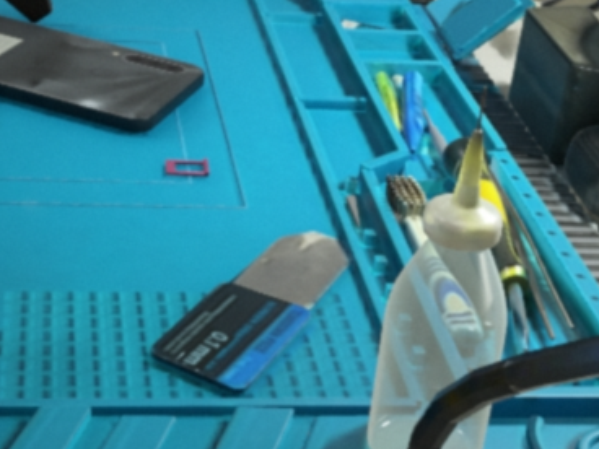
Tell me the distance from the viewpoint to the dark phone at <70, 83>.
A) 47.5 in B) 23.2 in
B
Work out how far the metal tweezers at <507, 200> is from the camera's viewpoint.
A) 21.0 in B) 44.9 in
A
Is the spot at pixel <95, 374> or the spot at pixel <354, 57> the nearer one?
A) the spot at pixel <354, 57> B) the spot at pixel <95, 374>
B
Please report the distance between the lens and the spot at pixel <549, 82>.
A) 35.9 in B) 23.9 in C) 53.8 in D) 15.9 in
B
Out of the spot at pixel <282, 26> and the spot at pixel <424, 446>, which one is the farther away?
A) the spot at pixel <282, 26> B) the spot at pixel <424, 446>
A
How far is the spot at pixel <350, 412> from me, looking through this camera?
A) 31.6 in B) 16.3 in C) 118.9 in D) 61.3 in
B
